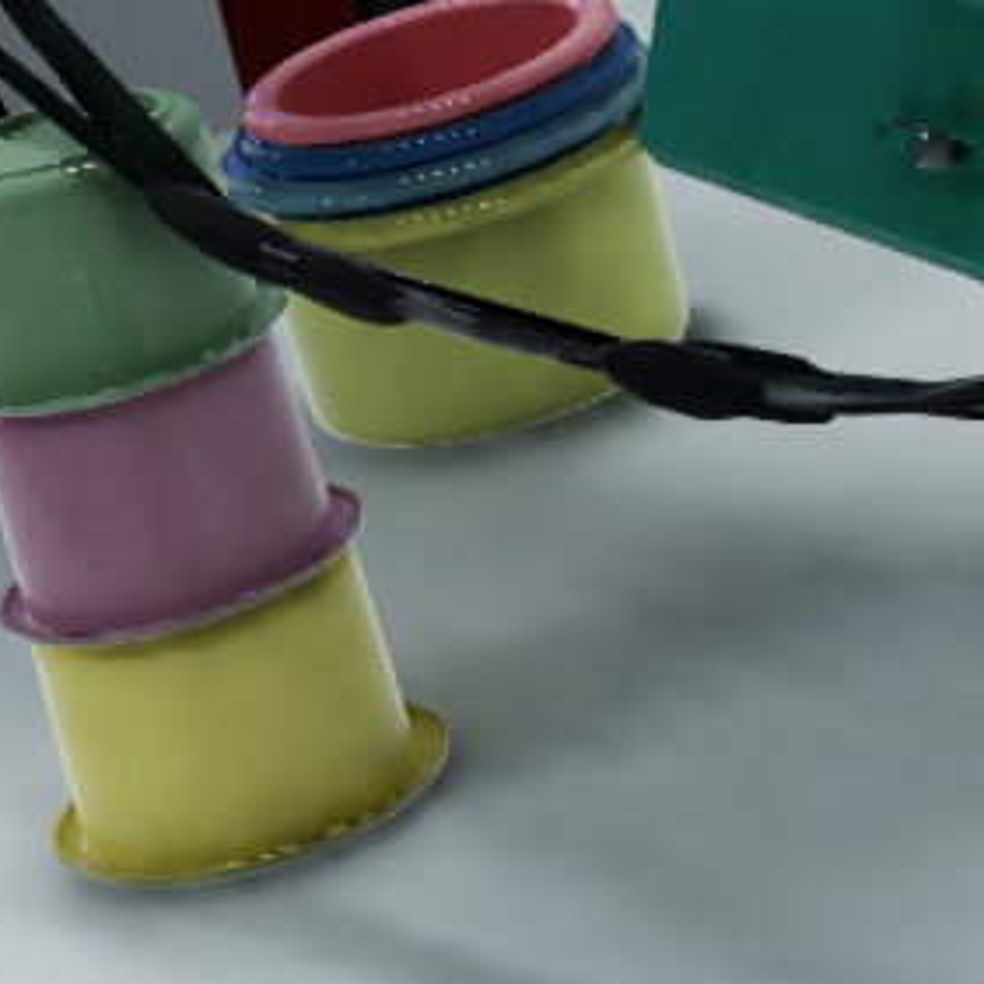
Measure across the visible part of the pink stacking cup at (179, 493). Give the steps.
Physical size ≈ 4.9 cm
Opposite edges: (7, 542), (314, 455)
Size in pixels = √((314 - 7)² + (542 - 455)²) = 319 px
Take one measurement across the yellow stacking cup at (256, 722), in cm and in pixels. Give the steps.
Physical size ≈ 5.3 cm
Opposite edges: (70, 782), (395, 679)
Size in pixels = √((395 - 70)² + (782 - 679)²) = 341 px
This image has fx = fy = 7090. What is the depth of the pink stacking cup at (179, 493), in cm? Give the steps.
Depth = focal length · physical size / size in pixels = 7090 · 4.9 / 319 = 108.9 cm
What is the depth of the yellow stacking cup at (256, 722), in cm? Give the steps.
Depth = focal length · physical size / size in pixels = 7090 · 5.3 / 341 = 110.2 cm
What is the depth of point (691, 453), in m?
1.22
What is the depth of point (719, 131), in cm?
107.8
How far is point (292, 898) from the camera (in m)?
1.09
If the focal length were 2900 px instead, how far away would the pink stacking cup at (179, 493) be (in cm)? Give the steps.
Depth = focal length · physical size / size in pixels = 2900 · 4.9 / 319 = 44.5 cm
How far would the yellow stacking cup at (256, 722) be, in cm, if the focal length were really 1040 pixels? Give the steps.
Depth = focal length · physical size / size in pixels = 1040 · 5.3 / 341 = 16.2 cm
